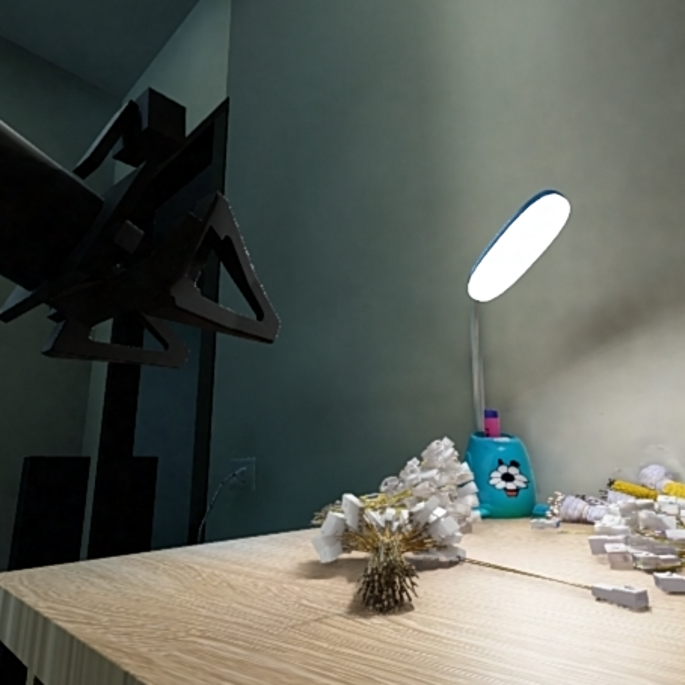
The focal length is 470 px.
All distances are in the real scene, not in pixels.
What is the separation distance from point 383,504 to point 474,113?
31.23 inches

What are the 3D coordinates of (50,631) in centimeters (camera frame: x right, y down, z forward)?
(-15.4, 15.3, 25.3)

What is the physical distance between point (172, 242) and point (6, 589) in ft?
0.954

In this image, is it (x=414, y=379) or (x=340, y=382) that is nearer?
(x=414, y=379)

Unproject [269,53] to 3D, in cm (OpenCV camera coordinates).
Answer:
(-23.7, -96.1, 160.8)

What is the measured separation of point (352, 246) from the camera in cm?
113.8

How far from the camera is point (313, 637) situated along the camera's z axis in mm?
213

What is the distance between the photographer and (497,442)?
67.8 centimetres

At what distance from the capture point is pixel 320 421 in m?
1.107

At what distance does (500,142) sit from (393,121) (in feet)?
1.052

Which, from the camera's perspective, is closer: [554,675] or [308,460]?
[554,675]

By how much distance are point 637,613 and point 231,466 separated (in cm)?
120.1

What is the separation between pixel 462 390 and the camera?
0.849 m

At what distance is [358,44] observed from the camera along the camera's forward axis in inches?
49.81

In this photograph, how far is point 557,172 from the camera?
0.794 m

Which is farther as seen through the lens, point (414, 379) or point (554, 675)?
point (414, 379)

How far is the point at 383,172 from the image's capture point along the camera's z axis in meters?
1.105
